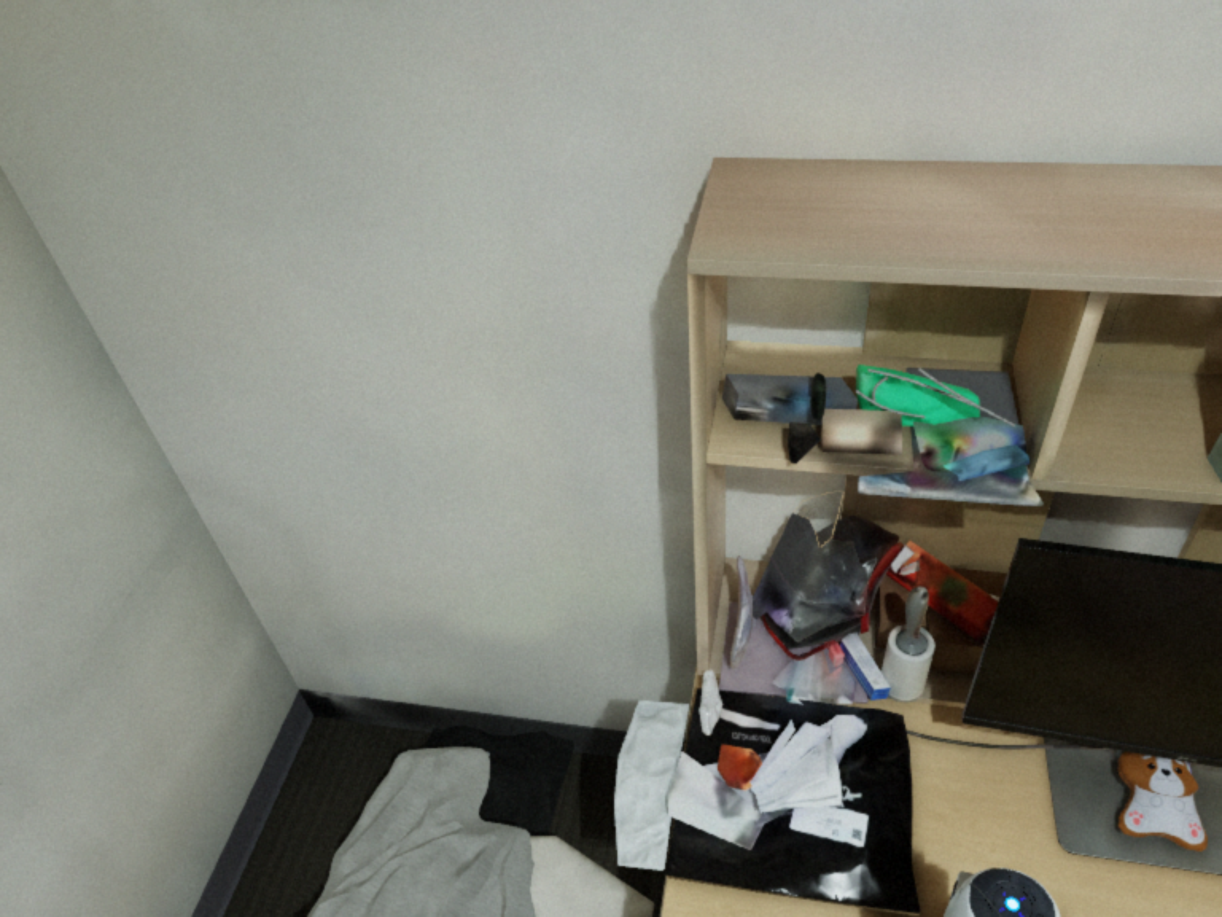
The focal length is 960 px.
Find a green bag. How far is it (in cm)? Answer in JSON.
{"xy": [874, 392], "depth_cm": 115.2}
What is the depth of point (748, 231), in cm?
103.6
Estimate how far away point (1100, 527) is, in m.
1.477
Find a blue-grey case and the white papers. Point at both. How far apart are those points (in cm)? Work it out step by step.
Blue-grey case: at (774, 403), depth ≈ 120.3 cm
White papers: at (790, 771), depth ≈ 130.8 cm
Difference in the image plane ≈ 49.9 cm
Depth difference = 130.8 - 120.3 = 10.5 cm
Total distance = √(difference in the image plane² + depth difference²) = √(49.9² + 10.5²) = 51.0 cm
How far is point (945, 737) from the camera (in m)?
1.418
